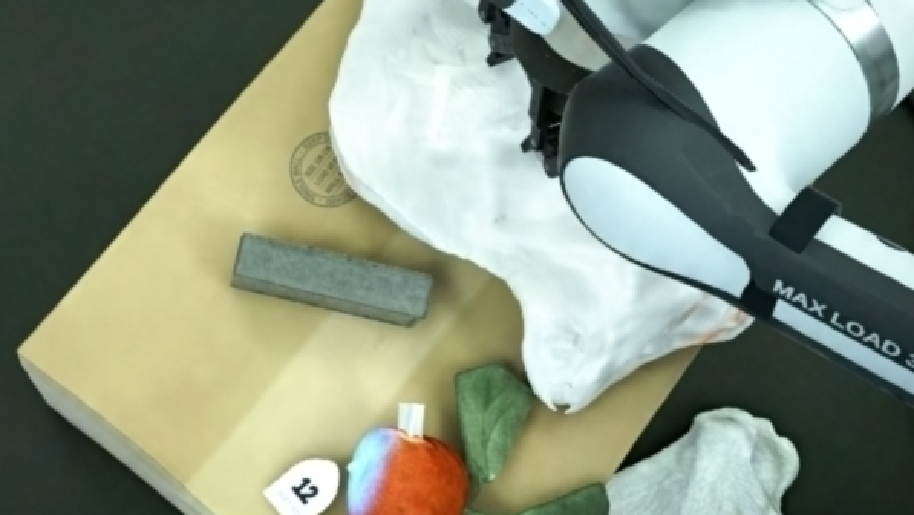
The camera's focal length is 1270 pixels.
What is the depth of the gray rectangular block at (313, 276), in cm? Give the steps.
Actual span: about 12.5 cm
Opposite edges: (236, 259), (428, 303)
Span in the image = sqrt((428 - 236)^2 + (303 - 259)^2) = 197 px
Depth = focal length * actual span / span in the image = 1270 * 12.5 / 197 = 80.6 cm
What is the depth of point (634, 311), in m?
0.840
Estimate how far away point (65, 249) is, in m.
1.093
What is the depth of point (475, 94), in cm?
83.2
